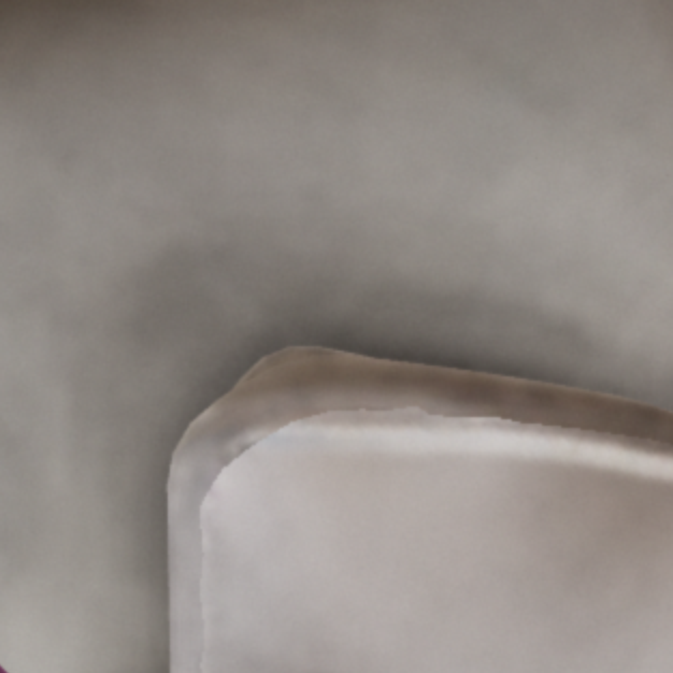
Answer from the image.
* **point (205, 205) depth (from camera) (centimetres):** 12.2
* **depth at point (600, 282) (centimetres):** 14.5
* **point (508, 510) z distance from camera (centimetres):** 11.3
